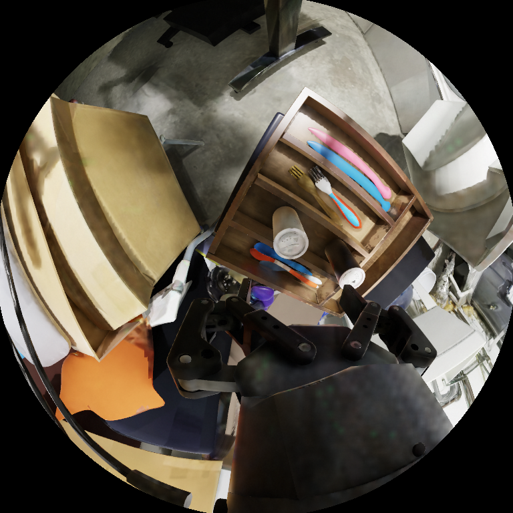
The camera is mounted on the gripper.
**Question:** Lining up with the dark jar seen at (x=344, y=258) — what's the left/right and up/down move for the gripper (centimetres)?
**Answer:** 8.8 centimetres to the right, 0.2 centimetres up

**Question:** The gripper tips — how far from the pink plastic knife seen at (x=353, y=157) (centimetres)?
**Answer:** 21.1 centimetres

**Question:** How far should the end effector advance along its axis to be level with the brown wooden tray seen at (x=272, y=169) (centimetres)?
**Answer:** 11.2 centimetres

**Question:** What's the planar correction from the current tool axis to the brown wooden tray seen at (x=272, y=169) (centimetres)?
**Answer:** 2.3 centimetres to the left, 12.8 centimetres up

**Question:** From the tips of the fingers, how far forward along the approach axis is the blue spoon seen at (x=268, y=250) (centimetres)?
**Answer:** 14.6 centimetres

